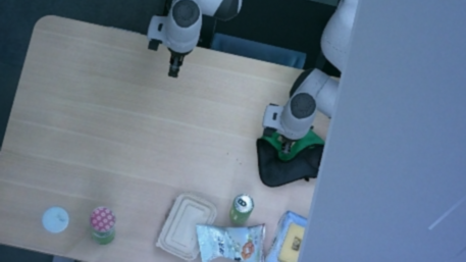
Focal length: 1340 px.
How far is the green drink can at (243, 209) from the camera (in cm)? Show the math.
Physical span ≈ 5.9 cm
Endpoints: (231, 205), (251, 213)
Span in the image = √((251 - 231)² + (213 - 205)²) = 22 px
Depth = focal length × physical span / span in the image = 1340 × 5.9 / 22 = 359.4 cm
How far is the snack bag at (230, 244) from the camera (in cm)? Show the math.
Physical span ≈ 8.9 cm
Endpoints: (230, 227), (230, 258)
Span in the image = 258 - 227 = 31 px
Depth = focal length × physical span / span in the image = 1340 × 8.9 / 31 = 384.7 cm
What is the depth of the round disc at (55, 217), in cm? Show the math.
Physical span ≈ 7.2 cm
Endpoints: (55, 206), (55, 232)
Span in the image = 232 - 206 = 26 px
Depth = focal length × physical span / span in the image = 1340 × 7.2 / 26 = 371.1 cm
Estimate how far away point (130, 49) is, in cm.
392.0
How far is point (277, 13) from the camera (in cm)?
471.7
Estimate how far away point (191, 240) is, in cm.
370.9
